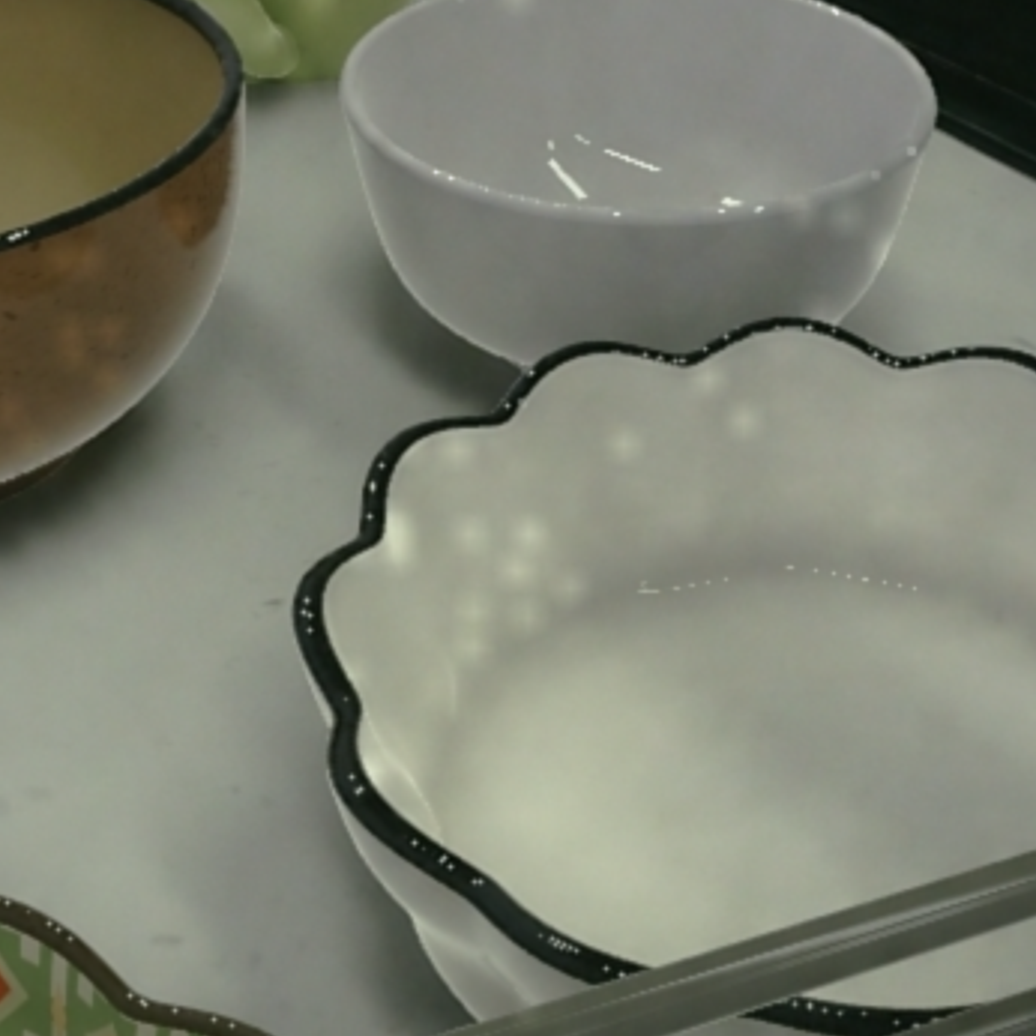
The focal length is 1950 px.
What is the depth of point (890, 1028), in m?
0.201
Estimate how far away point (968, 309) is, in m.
0.411
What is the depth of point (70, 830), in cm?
28.1
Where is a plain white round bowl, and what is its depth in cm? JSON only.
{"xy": [585, 193], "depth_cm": 41.9}
